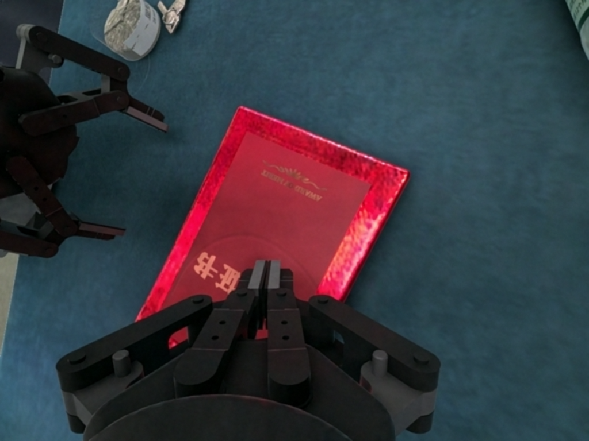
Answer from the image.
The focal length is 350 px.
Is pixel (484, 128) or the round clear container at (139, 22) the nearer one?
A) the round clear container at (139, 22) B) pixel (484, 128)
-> B) pixel (484, 128)
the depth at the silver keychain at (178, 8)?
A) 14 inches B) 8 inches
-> A) 14 inches
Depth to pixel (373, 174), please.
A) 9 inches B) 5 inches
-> A) 9 inches
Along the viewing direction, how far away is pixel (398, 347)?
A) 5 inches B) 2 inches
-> A) 5 inches
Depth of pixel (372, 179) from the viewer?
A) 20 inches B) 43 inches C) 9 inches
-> C) 9 inches
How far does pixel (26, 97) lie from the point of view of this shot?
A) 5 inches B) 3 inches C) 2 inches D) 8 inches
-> D) 8 inches
